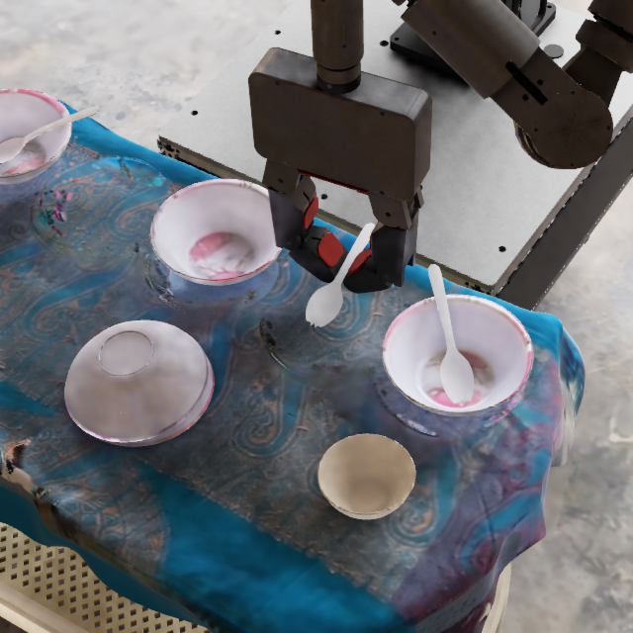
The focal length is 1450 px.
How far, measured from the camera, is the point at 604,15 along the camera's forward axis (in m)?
1.32

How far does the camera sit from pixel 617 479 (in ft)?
6.70

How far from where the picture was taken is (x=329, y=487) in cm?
144.6

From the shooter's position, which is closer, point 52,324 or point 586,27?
point 586,27

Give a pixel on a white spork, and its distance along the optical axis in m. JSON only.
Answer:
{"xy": [323, 300], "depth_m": 1.576}

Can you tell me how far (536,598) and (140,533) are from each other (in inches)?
27.37

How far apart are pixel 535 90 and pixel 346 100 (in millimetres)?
179

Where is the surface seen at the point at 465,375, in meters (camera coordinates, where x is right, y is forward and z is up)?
(0.159, 1.545, -0.063)

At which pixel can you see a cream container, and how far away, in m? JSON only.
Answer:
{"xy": [355, 466], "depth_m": 1.470}

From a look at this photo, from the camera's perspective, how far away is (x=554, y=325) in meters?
1.59

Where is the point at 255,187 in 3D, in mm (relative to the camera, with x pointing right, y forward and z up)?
(-71, 1687, 150)

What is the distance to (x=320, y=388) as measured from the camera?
1.56 metres

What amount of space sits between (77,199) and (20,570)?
0.50m

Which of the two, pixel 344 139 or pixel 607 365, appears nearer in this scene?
pixel 344 139

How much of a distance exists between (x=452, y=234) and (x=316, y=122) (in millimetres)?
437

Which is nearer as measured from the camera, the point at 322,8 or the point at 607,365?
the point at 322,8

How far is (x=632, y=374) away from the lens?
2161mm

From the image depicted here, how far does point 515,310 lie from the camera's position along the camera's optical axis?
5.271 ft

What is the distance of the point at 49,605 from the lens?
1845 mm
